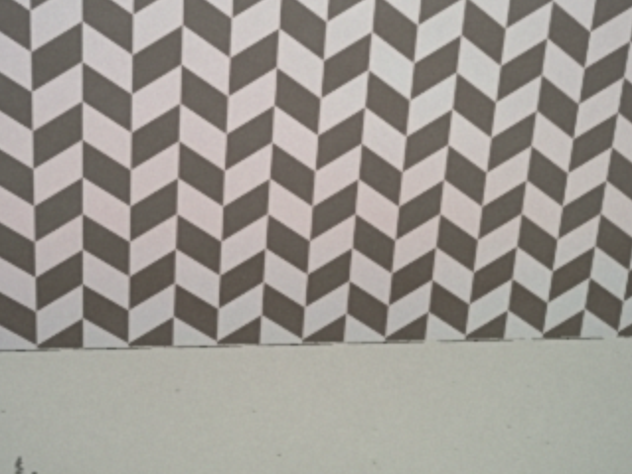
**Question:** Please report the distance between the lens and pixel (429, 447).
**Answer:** Approx. 38.4 centimeters.

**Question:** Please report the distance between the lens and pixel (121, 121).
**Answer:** Approx. 44.6 centimeters.

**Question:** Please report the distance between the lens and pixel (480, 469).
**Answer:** Approx. 37.2 centimeters.

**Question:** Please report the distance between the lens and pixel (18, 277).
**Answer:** Approx. 46.0 centimeters.

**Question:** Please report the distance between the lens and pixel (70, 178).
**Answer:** Approx. 44.9 centimeters.

